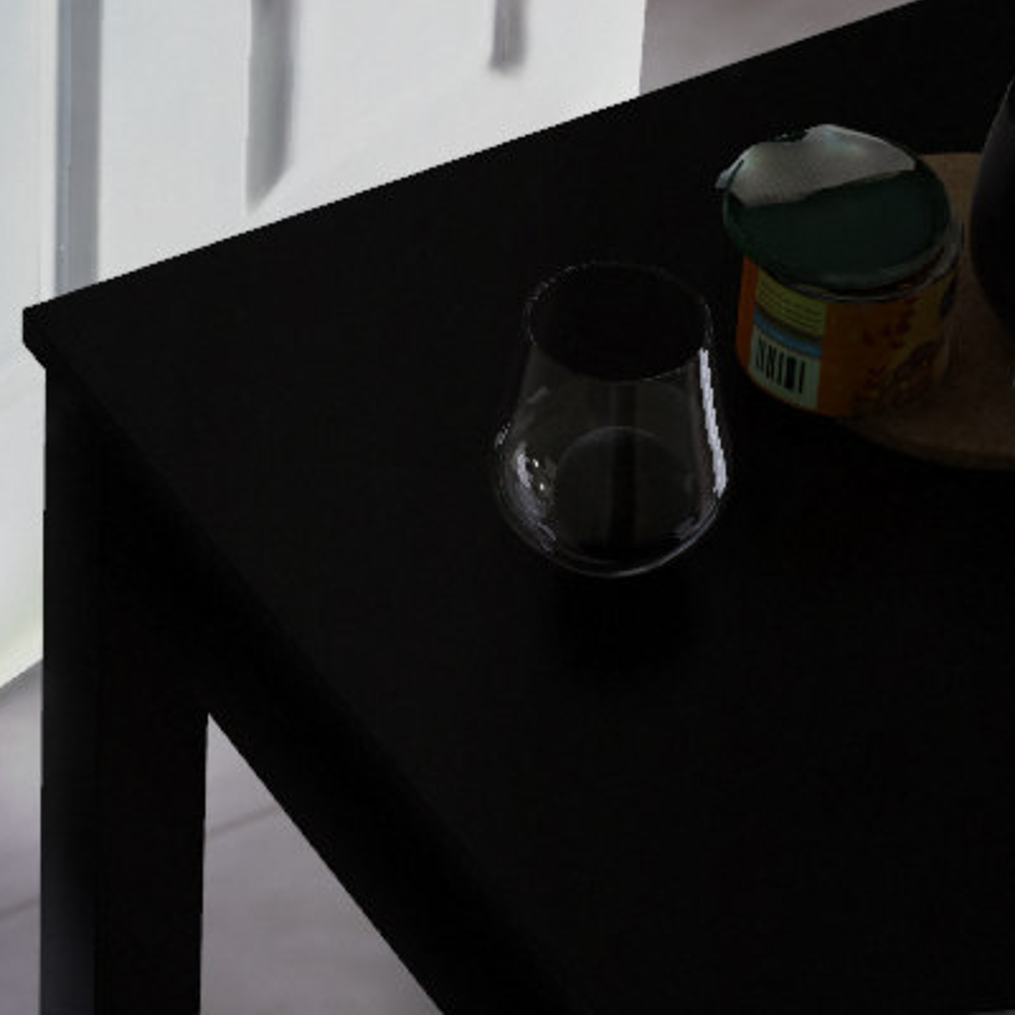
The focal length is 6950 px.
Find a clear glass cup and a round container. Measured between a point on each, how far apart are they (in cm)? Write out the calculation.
Clear glass cup: pixel (579, 478), depth ≈ 257.1 cm
Round container: pixel (897, 333), depth ≈ 266.9 cm
Difference in the image plane ≈ 12.9 cm
Depth difference = 266.9 − 257.1 = 9.8 cm
Distance = √(difference in the image plane² + depth difference²) = √(12.9² + 9.8²) = 16.2 cm
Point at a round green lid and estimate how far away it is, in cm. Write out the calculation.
Pixel: (861, 216)
Edge pixels: (731, 236), (948, 200)
Span in the image = √((948 − 731)² + (236 − 200)²) = 220 px
Actual span ≈ 9.0 cm
Depth = focal length × actual span / span in the image = 6950 × 9.0 / 220 = 284.3 cm
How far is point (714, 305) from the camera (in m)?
2.75
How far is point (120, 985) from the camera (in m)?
2.90
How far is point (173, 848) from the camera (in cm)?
286.8
